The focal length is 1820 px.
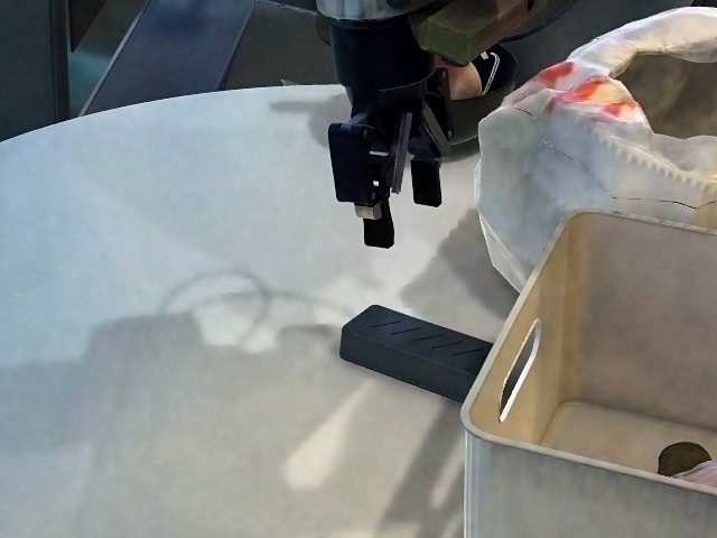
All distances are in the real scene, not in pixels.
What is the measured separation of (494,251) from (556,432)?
0.207 metres

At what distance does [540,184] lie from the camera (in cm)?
139.0

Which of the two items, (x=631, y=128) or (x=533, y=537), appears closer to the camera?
(x=533, y=537)

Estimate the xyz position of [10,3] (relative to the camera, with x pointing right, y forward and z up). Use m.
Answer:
(-0.473, 2.476, 0.360)

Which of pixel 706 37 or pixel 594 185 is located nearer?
pixel 594 185

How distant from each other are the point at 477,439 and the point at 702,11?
645 millimetres

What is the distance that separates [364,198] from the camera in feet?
4.248

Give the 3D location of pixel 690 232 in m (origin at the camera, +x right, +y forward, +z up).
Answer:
(0.233, 1.281, 0.026)

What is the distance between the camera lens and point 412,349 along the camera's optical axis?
4.536ft

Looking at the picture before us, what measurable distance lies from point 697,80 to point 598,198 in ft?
1.113

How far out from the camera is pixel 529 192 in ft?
4.615

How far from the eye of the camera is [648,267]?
1.304 meters

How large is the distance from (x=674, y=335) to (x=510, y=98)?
27.4cm

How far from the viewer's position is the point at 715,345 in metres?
1.315

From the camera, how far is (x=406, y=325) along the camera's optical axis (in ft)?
4.636

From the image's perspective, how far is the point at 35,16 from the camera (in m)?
2.482

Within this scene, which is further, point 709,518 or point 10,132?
point 10,132
